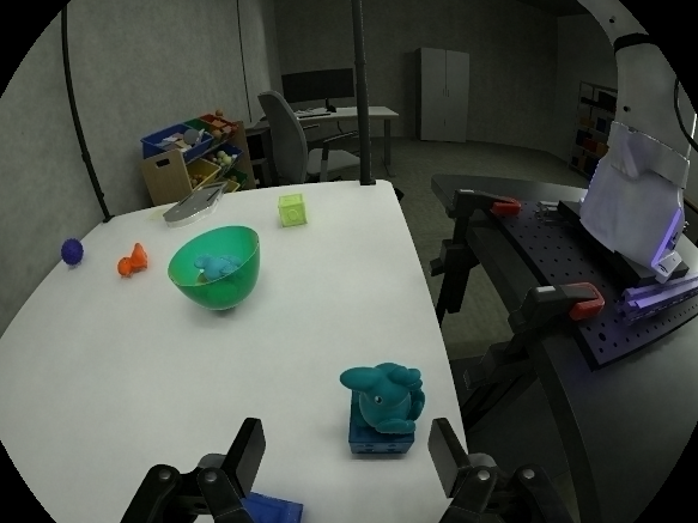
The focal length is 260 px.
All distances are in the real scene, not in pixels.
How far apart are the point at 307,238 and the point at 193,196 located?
509 mm

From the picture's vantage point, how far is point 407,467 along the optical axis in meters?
0.194

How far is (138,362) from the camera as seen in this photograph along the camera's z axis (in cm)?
28.9

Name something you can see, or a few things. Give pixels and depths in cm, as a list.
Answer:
- lime green cube (291, 218): 55.3 cm
- dark teal cube (371, 439): 17.8 cm
- purple ball (74, 247): 50.4 cm
- orange toy (127, 266): 45.0 cm
- green bowl (207, 298): 31.8 cm
- chair (322, 163): 171.0 cm

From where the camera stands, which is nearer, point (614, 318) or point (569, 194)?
point (614, 318)

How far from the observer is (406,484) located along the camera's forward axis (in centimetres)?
18.1

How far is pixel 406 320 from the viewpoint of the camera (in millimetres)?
345

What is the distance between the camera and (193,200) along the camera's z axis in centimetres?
71.9

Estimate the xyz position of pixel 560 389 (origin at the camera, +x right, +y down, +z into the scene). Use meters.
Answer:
(0.169, 0.100, 0.145)

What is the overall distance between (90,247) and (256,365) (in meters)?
0.878

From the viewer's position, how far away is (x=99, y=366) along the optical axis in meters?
0.271

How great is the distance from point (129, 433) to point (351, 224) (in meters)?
0.541

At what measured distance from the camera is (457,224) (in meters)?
0.337

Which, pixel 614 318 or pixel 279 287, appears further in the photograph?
pixel 279 287

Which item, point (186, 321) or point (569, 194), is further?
point (569, 194)

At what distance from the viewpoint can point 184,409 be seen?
0.789 feet

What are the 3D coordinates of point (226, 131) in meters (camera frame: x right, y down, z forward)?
(-0.801, -0.869, 1.478)

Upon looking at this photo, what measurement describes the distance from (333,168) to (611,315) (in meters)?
1.844
